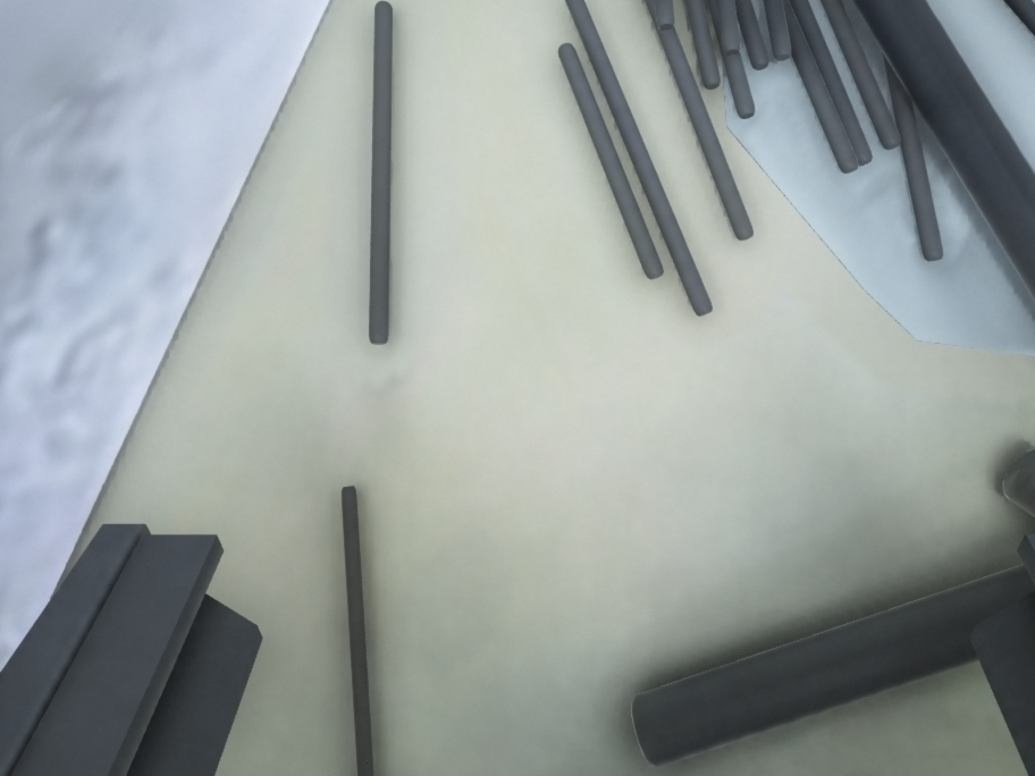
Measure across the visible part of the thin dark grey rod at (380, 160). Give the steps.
True size: about 7.1 cm
Edge pixels: (378, 344), (383, 1)
Apparent size = sqrt((383 - 378)^2 + (344 - 1)^2) = 343 px
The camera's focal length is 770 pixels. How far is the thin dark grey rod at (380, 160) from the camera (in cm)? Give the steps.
Distance = focal length * true size / apparent size = 770 * 7.1 / 343 = 15.9 cm
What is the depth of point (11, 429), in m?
0.14
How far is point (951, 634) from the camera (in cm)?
12.0
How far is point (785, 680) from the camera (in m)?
0.12
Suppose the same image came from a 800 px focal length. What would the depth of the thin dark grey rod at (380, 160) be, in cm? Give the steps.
Distance = focal length * true size / apparent size = 800 * 7.1 / 343 = 16.6 cm
